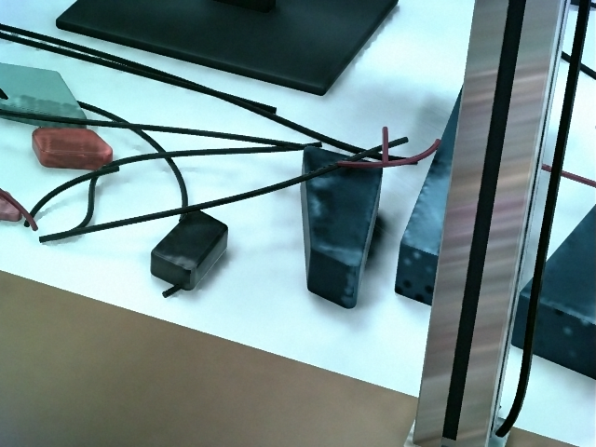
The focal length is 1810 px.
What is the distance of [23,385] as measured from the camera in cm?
101.4

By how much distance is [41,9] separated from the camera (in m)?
1.393

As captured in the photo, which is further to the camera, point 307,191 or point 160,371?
point 307,191

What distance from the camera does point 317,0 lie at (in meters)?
1.417

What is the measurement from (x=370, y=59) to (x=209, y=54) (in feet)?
0.406

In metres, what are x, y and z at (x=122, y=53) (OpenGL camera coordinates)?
(-0.131, 0.127, -1.346)

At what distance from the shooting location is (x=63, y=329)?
1.059 m

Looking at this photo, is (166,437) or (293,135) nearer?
(166,437)

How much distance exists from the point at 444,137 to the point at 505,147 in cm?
33.1

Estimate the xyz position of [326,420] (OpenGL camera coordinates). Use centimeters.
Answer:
(1.6, -11.0, -100.8)

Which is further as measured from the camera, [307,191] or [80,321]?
[307,191]

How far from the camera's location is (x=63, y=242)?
1140 mm

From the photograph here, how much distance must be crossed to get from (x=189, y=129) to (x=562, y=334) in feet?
1.000

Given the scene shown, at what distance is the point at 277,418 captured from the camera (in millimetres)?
1006

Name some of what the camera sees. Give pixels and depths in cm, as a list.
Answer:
- small red block (80, 154): 120.2 cm
- black adapter (183, 255): 110.6 cm

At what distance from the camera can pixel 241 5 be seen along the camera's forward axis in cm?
139.8

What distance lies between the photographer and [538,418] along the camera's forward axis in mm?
1030

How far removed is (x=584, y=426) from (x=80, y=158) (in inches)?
15.28
